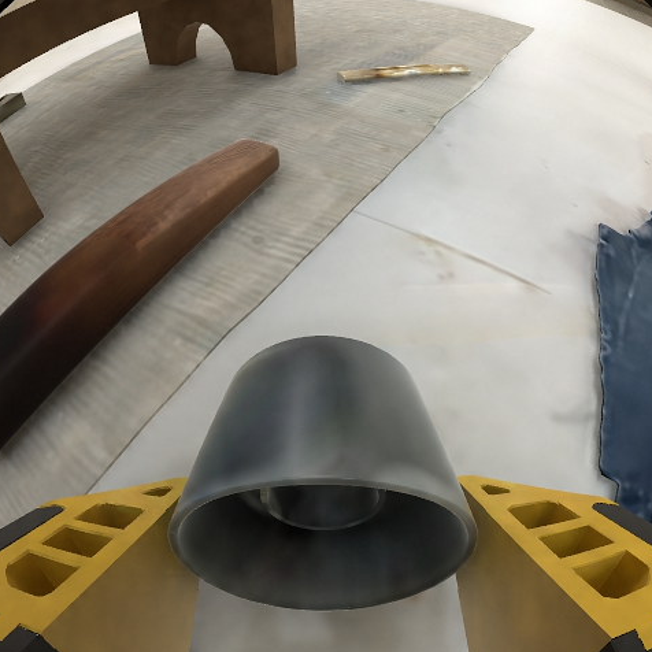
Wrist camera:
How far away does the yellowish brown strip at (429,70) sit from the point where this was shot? Roughly 35.6 cm.
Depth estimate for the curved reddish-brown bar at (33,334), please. The curved reddish-brown bar at (33,334) sits about 14.0 cm away.
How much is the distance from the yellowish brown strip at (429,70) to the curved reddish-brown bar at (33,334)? ~41.6 cm
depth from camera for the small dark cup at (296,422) Depth: 6.4 cm.
